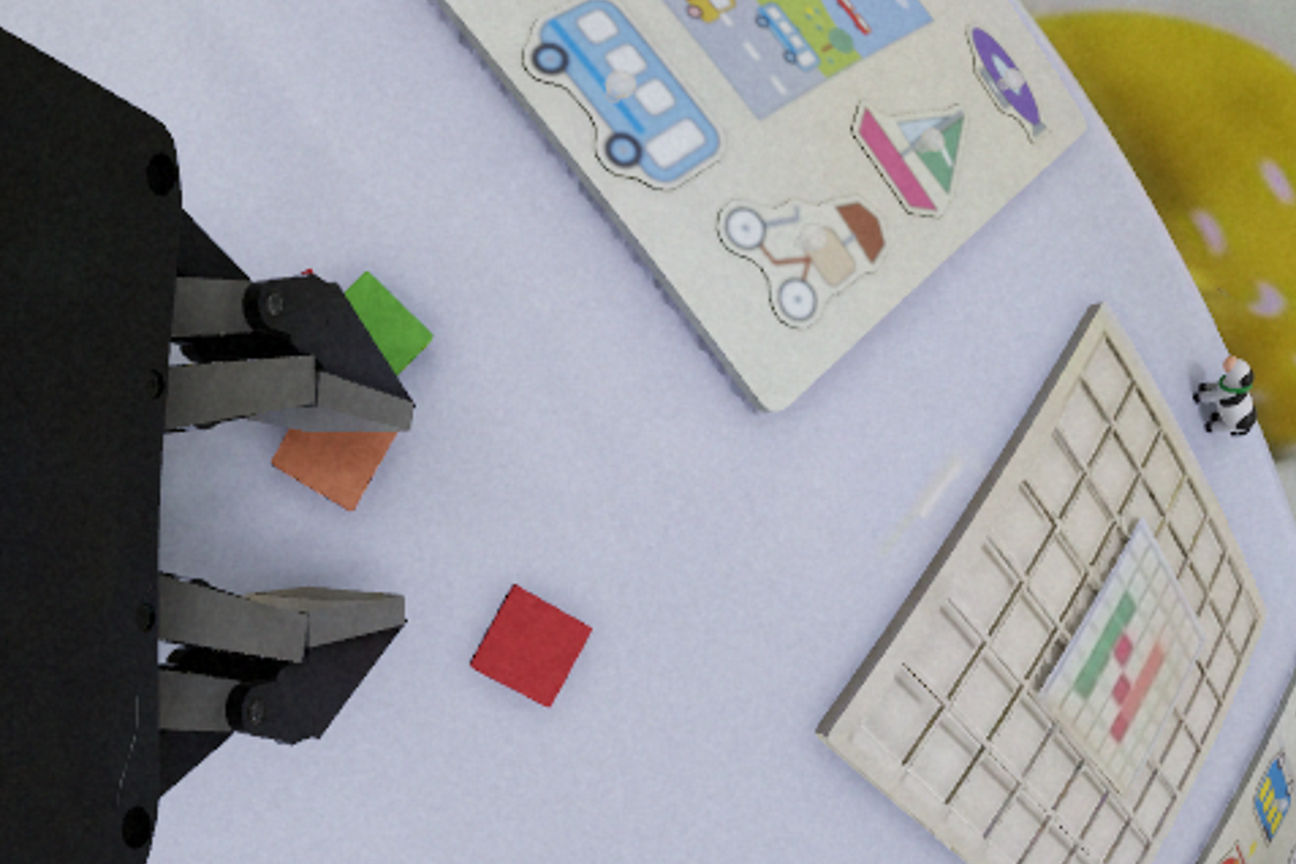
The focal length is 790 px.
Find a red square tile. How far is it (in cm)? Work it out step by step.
Position in the image: (542, 634)
Endpoints: (509, 686), (553, 605)
Size in the image = √((553 − 509)² + (686 − 605)²) = 92 px
Real size ≈ 2.5 cm
Depth = focal length × real size ÷ size in the image = 790 × 2.5 ÷ 92 = 21.5 cm
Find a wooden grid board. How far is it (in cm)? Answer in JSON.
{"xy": [1031, 561], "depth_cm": 28.7}
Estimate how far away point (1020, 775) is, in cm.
28.2
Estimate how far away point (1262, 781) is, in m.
0.381
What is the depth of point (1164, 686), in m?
0.323
